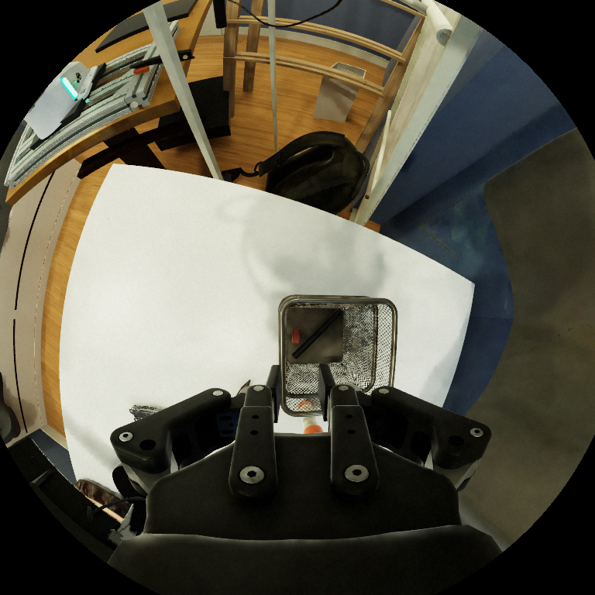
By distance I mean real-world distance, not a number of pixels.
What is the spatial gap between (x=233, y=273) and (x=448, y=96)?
0.624 metres

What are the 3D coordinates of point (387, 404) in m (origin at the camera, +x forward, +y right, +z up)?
(0.084, 0.038, -0.045)

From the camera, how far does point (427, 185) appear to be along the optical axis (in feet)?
2.081

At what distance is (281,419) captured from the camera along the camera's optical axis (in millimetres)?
303

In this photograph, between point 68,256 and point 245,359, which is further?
point 68,256

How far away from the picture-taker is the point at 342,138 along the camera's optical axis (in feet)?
1.975

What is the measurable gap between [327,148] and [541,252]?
2.321 ft

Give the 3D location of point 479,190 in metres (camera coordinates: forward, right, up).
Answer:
(0.406, 0.473, 0.277)

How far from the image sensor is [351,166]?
23.76 inches

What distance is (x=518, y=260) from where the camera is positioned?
186mm

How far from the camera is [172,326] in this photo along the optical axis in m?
0.287

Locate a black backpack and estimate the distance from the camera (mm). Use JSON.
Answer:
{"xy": [319, 181], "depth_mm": 672}

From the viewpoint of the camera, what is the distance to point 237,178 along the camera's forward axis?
1.007 meters

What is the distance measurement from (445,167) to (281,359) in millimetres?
733

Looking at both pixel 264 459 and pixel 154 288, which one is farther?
pixel 154 288

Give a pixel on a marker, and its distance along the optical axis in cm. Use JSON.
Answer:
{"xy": [335, 316], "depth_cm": 26.9}

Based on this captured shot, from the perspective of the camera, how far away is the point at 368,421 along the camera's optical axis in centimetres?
8.8

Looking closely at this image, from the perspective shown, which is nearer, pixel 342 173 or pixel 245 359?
pixel 245 359

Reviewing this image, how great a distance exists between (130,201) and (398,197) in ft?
2.895

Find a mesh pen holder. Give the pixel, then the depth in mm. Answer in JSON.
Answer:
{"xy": [310, 309], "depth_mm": 275}
